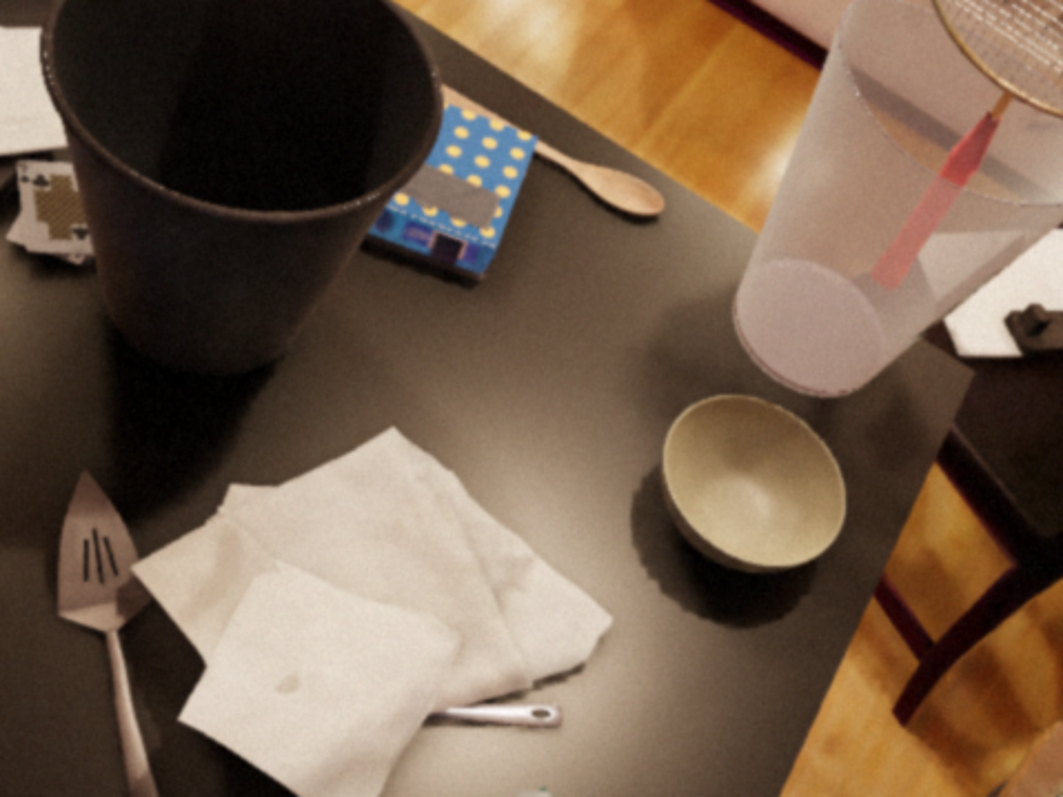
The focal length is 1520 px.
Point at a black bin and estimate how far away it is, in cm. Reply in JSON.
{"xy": [309, 96], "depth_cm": 123.3}
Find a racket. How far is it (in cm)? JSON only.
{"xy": [975, 147], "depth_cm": 123.5}
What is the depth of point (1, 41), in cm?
129.7
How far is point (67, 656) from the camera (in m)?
1.076
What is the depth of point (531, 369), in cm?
134.7
